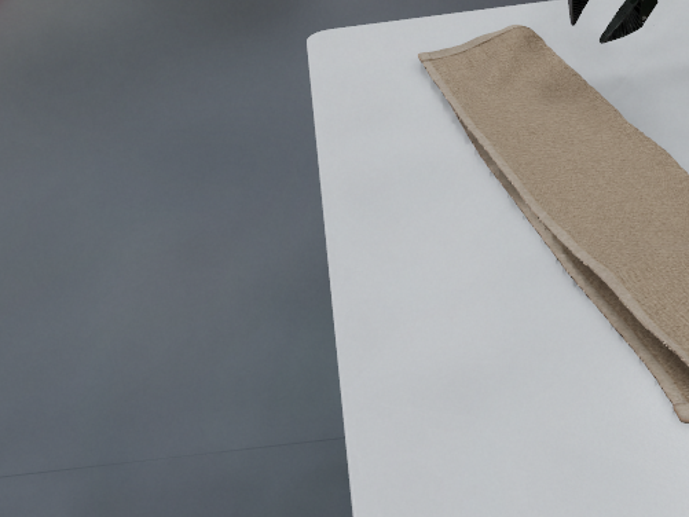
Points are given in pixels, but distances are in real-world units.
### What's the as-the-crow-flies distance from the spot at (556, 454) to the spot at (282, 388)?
141.0cm

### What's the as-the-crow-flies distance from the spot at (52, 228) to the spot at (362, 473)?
224.6cm

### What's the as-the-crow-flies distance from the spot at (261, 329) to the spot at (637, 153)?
134.0cm

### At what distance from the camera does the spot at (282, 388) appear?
213.9cm

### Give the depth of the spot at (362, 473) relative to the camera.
76.8cm

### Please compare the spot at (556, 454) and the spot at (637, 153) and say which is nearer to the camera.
the spot at (556, 454)

